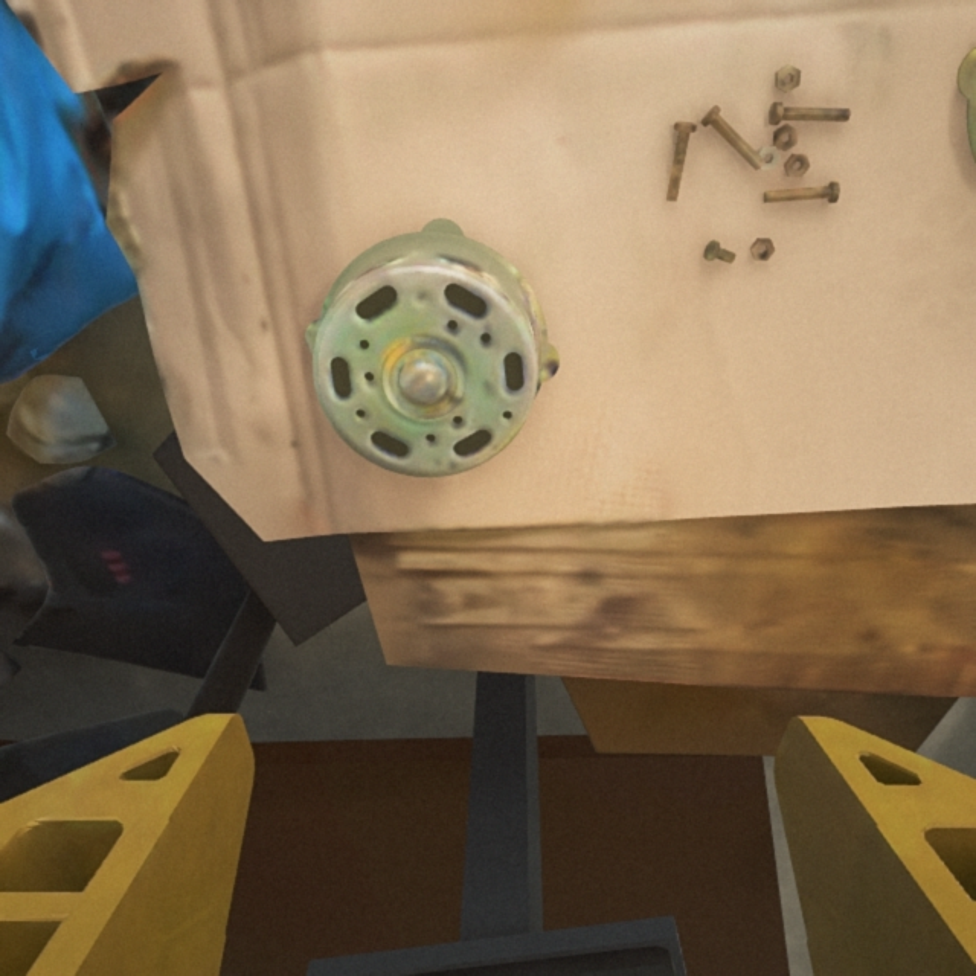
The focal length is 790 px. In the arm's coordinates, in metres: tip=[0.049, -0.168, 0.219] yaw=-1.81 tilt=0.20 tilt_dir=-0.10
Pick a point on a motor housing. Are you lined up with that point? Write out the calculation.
Motor housing: pixel (423, 360)
Going straight down, the gripper lands at: (513, 345)
Offset right in the picture ≈ -0.029 m
Offset up in the picture ≈ -0.004 m
Picture right, in the arm's axes = (cos(yaw), sin(yaw)) = (cos(-1.81), sin(-1.81)) = (-0.237, -0.972)
Picture up, in the arm's axes = (-sin(yaw), cos(yaw)) = (0.972, -0.237)
Move = offset right · picture right + offset up · picture up = -0.029 · (-0.237, -0.972) + (-0.004) · (0.972, -0.237) = (0.003, 0.029) m
Target = tip + move = (0.049, -0.168) + (0.003, 0.029) = (0.052, -0.139) m
Length of the move = √(0.003² + 0.029²) = 0.029 m
Lined up (within 0.02 m)? 0.029 ≥ 0.02, so no
